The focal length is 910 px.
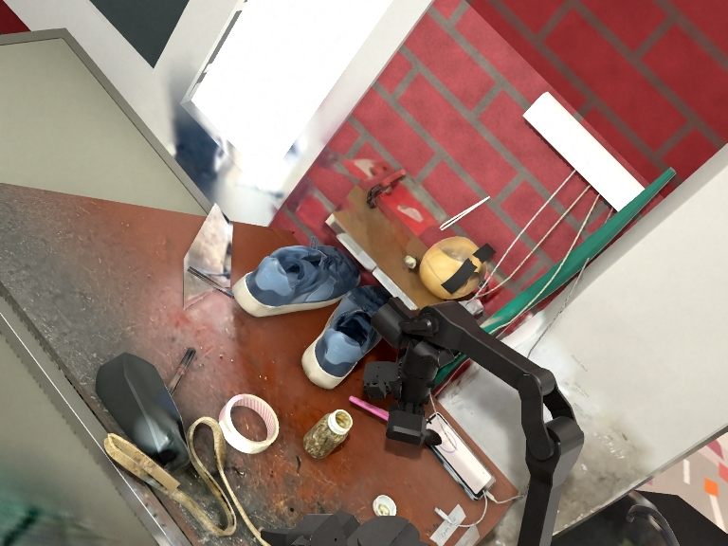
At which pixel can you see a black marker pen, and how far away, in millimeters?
(176, 377), 1388 millimeters

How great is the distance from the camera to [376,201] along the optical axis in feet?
5.520

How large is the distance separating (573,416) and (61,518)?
0.820 metres

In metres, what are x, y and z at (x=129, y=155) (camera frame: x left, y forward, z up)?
(0.441, 1.700, 0.220)

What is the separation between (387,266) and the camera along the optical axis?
1574 millimetres

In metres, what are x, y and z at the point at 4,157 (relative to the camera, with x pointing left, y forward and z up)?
(0.610, 1.534, 0.195)

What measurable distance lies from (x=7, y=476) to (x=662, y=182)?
1.158 meters

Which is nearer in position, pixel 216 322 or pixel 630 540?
pixel 216 322

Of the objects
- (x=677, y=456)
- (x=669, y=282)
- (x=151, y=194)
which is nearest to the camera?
(x=669, y=282)

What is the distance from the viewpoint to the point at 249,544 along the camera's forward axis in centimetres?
129.3

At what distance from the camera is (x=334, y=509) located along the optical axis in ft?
4.649

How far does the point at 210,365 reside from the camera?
1459 millimetres

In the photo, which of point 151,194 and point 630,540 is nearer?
point 151,194

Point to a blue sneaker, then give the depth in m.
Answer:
(284, 293), 1.546 m

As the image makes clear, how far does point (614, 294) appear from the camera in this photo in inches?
57.23

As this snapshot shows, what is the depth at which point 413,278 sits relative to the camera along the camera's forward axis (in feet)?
5.240

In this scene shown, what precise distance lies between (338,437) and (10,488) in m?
0.567

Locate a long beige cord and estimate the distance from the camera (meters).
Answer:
(152, 477), 1.263 meters

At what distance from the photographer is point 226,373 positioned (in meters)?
1.467

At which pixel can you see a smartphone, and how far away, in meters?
(469,481), 1.612 meters

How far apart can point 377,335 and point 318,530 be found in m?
0.789
